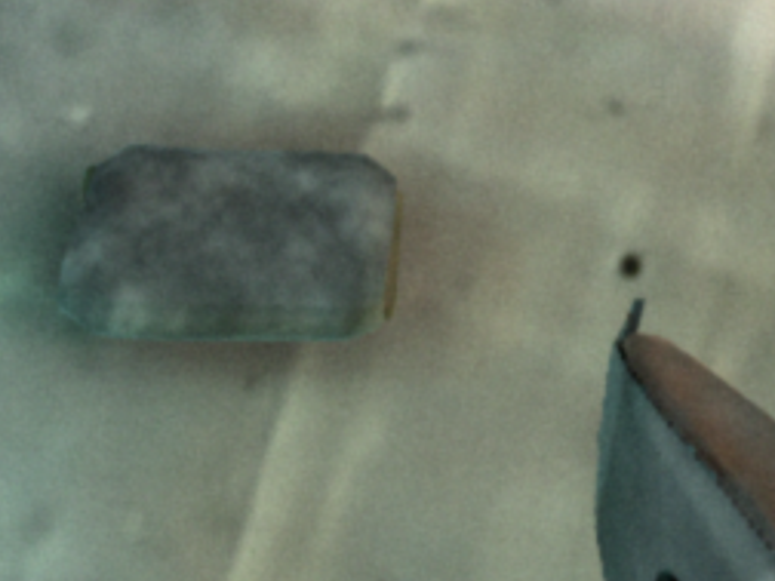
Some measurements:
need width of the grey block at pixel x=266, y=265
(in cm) 2.2
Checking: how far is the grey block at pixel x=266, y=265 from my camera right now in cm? 16.4
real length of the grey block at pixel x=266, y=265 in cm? 3.7
